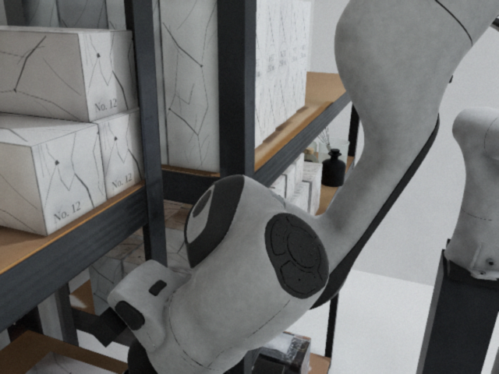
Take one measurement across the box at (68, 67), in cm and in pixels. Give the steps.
True size: about 9.3 cm
Edges: (67, 119), (70, 28)
Size in the image = sqrt((70 - 67)^2 + (119 - 28)^2) = 91 px
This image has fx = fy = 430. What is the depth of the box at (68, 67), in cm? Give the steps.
Distance = focal length * true size / size in the image = 430 * 9.3 / 91 = 43.9 cm
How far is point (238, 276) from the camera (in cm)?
33.0
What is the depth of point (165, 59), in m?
0.60
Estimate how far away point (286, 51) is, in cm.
87.1
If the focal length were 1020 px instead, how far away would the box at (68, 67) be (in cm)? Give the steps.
Distance = focal length * true size / size in the image = 1020 * 9.3 / 91 = 104.2 cm
